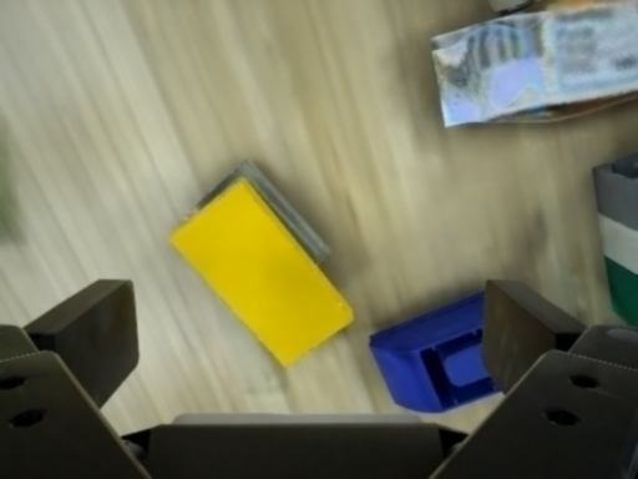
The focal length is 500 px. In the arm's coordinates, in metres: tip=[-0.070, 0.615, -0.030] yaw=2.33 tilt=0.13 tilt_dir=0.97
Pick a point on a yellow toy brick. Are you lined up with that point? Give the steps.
Yellow toy brick: at (242, 266)
Going straight down, the gripper lands at: (308, 235)
Error right in the image ≈ -0.023 m
Error up in the image ≈ -0.005 m
Image right, in the arm's axes = (cos(yaw), sin(yaw)) = (cos(2.33), sin(2.33)) = (-0.688, 0.725)
Image up, in the arm's axes = (-sin(yaw), cos(yaw)) = (-0.725, -0.688)
Move = error right * image right + error up * image up = -0.023 * (-0.688, 0.725) + (-0.005) * (-0.725, -0.688) = (0.019, -0.013) m
New position = tip + move = (-0.070, 0.615) + (0.019, -0.013) = (-0.051, 0.602) m
Length of the move = sqrt(0.019^2 + (-0.013)^2) = 0.023 m
Lined up (within 0.02 m)? 0.023 >= 0.02, so no
